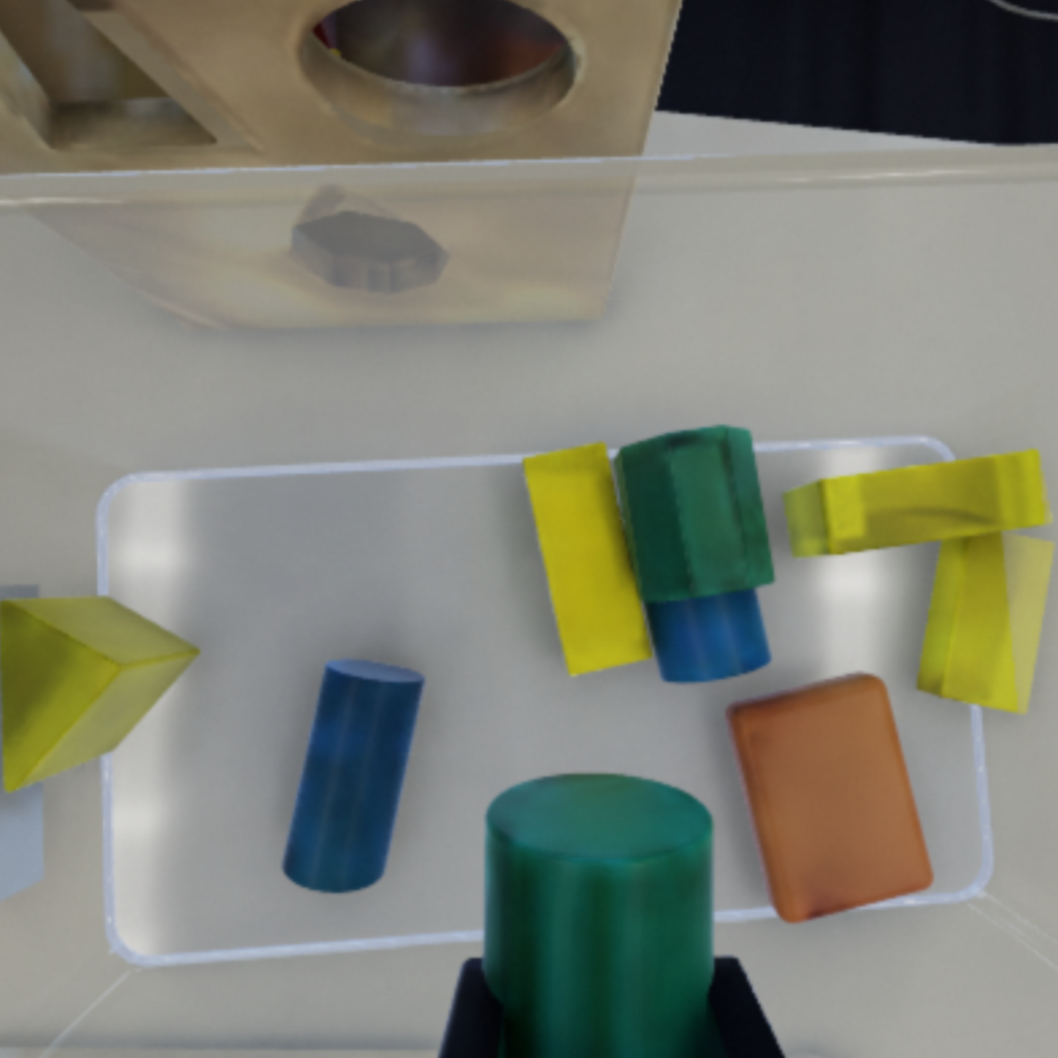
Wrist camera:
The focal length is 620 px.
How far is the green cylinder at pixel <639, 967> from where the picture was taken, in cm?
6.7 cm
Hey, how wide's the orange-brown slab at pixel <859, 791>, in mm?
50 mm
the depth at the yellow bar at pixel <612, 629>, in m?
0.178 m
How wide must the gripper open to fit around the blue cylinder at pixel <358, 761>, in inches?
1.1 in
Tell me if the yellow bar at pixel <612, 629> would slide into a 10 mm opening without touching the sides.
no
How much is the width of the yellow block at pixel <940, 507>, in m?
0.022 m
